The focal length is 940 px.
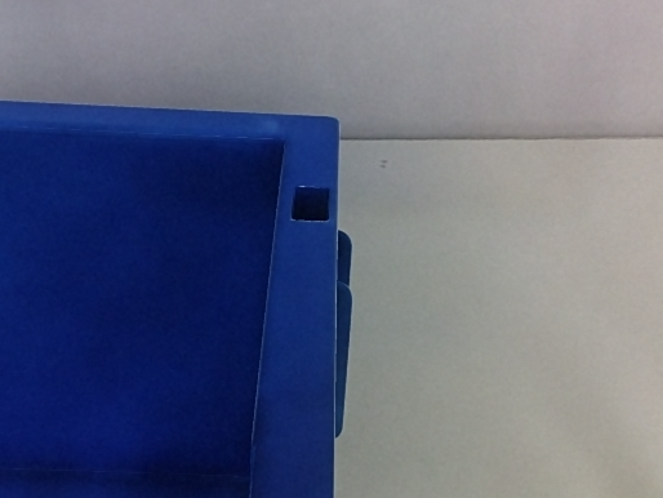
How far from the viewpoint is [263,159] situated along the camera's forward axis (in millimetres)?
207

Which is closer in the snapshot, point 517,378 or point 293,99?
point 517,378

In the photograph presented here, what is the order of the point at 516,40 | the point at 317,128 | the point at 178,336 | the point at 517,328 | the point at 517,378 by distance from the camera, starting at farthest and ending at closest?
the point at 516,40, the point at 517,328, the point at 517,378, the point at 178,336, the point at 317,128

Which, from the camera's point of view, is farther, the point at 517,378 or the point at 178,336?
the point at 517,378

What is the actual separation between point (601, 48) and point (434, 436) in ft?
0.742

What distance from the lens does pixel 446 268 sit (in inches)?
14.14

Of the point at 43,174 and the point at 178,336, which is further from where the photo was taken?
the point at 178,336

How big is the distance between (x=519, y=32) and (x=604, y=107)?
6.2 cm

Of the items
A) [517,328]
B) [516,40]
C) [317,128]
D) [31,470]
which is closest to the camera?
[317,128]

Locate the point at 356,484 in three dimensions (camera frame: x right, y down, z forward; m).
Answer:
(0.007, 0.069, 0.272)

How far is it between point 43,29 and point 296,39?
10.6 centimetres

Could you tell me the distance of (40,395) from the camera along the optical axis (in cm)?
24.9

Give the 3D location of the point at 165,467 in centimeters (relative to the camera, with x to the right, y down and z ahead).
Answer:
(-4.7, 6.2, 26.5)

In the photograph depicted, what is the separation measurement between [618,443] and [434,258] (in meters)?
0.105

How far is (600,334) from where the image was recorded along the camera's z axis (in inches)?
13.08

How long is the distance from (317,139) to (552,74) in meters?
0.261

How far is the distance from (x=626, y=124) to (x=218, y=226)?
0.299m

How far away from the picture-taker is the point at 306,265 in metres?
0.167

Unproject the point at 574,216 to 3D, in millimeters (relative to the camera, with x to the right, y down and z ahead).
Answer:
(103, -14, 394)

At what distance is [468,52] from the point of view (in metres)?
0.423

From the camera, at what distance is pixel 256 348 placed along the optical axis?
0.239m

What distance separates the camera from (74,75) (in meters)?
0.407

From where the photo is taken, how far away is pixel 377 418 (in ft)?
0.963
